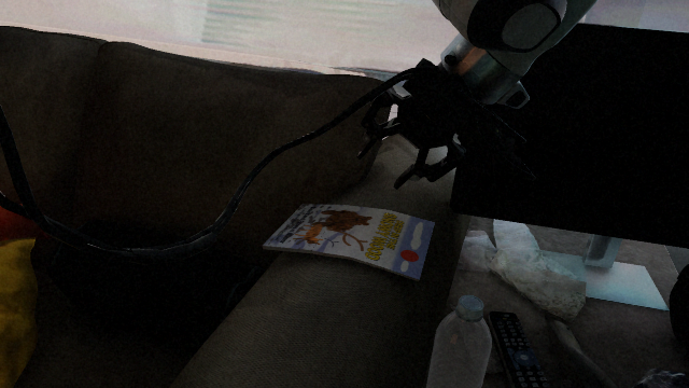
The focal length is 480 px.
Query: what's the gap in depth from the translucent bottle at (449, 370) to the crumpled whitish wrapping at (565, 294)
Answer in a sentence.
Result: Taking the translucent bottle at (449, 370) as the reference, the crumpled whitish wrapping at (565, 294) is farther away by 29.5 cm.
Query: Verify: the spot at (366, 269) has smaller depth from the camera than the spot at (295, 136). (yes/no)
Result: yes
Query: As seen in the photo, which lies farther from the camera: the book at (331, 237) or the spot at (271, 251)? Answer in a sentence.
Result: Depth comparison of the book at (331, 237) and the spot at (271, 251): the farther is the spot at (271, 251).
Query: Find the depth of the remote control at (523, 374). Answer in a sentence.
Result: The remote control at (523, 374) has a depth from the camera of 65.7 cm.
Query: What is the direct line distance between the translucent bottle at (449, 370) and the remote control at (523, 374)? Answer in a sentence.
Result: Going straight from the translucent bottle at (449, 370) to the remote control at (523, 374) covers 18.2 cm.
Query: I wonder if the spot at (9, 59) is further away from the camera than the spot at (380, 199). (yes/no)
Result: yes
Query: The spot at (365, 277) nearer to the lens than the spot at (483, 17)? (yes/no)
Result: no
